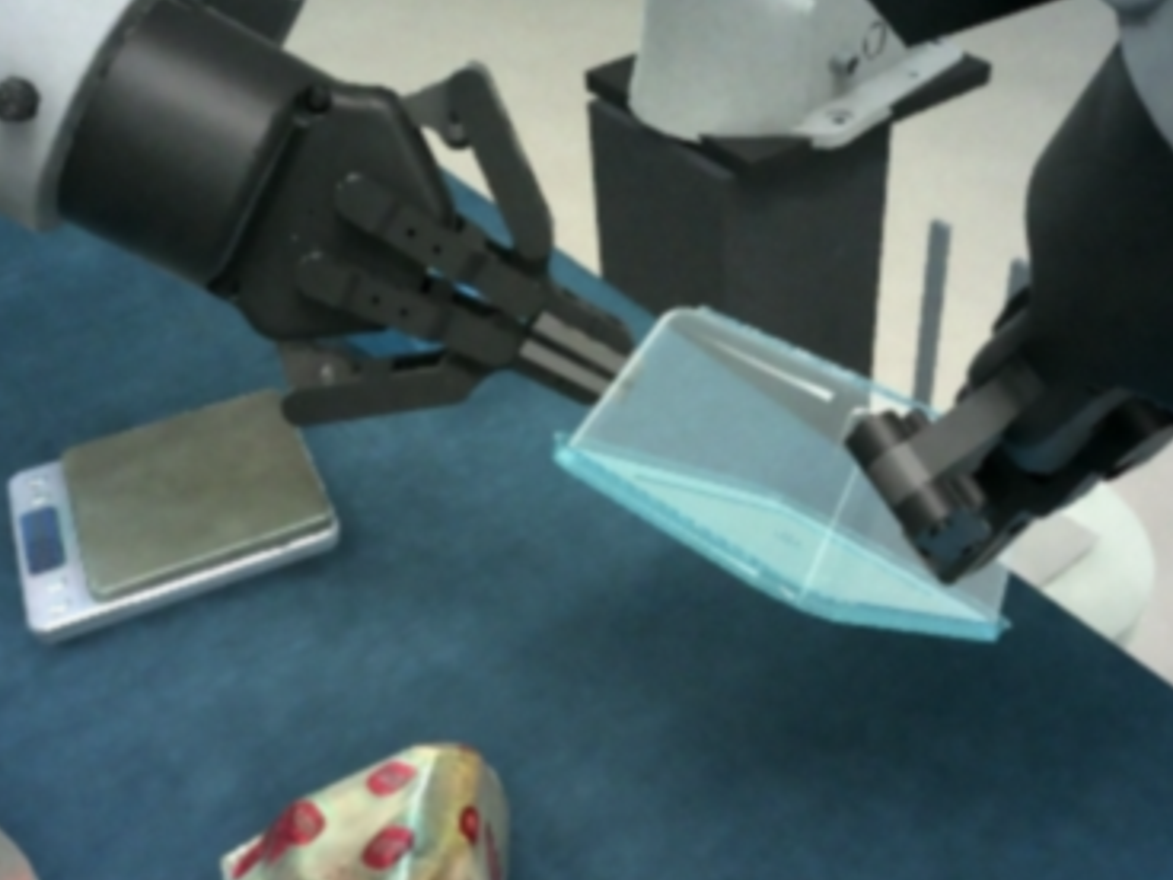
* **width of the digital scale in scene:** 12.2 cm.
